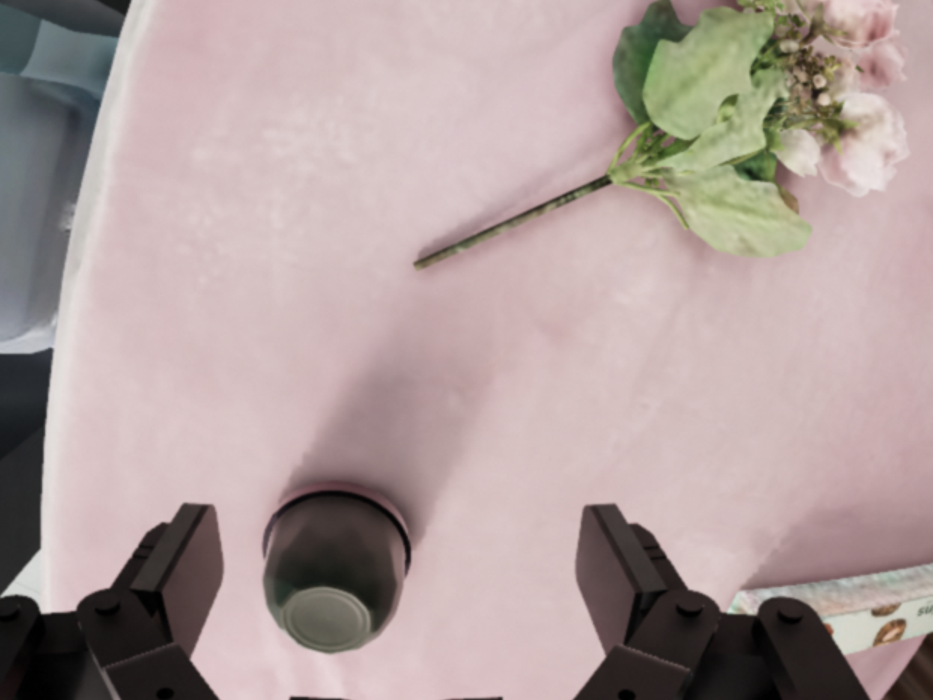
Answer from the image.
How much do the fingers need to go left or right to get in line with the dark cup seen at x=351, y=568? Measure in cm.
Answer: left: 2.3 cm
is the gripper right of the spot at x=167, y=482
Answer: yes
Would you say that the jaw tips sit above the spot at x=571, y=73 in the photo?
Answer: no
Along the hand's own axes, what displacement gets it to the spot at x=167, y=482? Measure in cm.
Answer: left: 13.4 cm; down: 8.3 cm; forward: 17.6 cm
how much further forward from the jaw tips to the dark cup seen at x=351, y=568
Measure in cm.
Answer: 11.3 cm
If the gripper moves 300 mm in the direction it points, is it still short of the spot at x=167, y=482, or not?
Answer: no
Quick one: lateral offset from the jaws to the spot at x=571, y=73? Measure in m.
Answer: right: 0.084 m
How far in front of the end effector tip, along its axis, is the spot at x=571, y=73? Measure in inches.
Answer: 7.0 in
